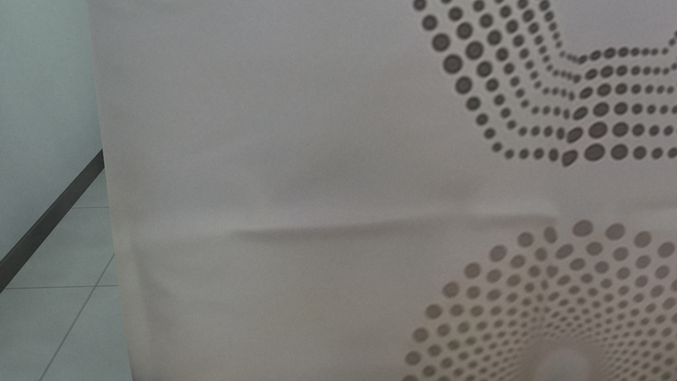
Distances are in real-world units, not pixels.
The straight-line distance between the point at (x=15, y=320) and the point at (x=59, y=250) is 42 cm.
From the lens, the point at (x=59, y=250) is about 223 cm away.
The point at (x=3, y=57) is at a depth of 206 cm.
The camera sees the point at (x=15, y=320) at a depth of 184 cm.
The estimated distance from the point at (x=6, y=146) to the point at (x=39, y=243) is 39 cm.
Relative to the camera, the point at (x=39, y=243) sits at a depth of 226 cm.
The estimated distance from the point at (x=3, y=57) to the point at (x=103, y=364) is 108 cm.
